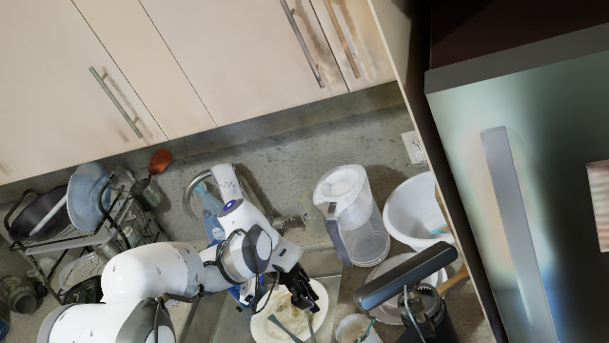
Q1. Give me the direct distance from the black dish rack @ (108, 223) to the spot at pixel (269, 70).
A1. ~3.3 feet

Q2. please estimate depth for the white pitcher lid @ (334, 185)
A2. ~5.1 feet

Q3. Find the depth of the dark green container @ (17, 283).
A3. ~7.1 feet

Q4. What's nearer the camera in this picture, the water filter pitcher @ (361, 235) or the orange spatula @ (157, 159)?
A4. the water filter pitcher

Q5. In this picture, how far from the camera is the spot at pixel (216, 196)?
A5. ~6.2 feet

